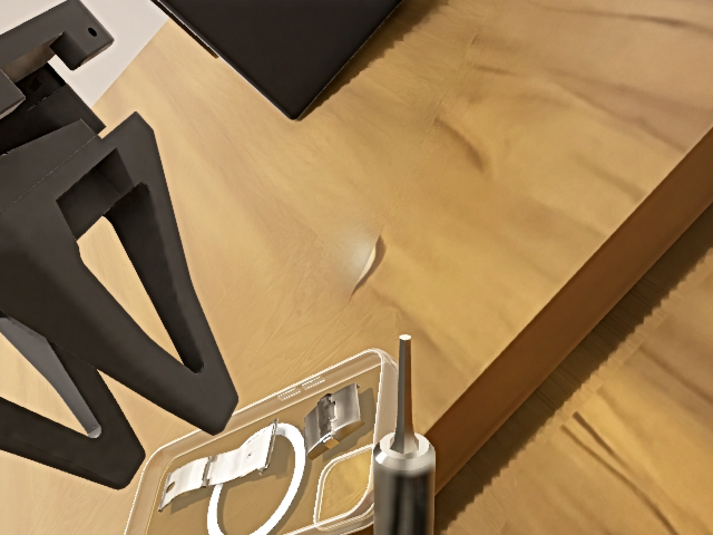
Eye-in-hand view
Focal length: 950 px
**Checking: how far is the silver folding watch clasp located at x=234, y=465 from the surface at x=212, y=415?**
approx 19.6 cm

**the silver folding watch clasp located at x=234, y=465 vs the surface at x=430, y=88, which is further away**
The more distant is the surface at x=430, y=88.

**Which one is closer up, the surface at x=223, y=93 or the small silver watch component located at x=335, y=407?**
Closer: the small silver watch component located at x=335, y=407

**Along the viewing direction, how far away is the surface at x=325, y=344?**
The depth is 43.7 cm.

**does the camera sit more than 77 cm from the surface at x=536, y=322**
No.

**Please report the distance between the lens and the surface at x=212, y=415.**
Approximately 23.5 cm.

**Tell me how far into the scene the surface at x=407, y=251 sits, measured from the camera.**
Approximately 43.6 cm.

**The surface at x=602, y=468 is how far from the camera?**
32.5 cm, roughly.

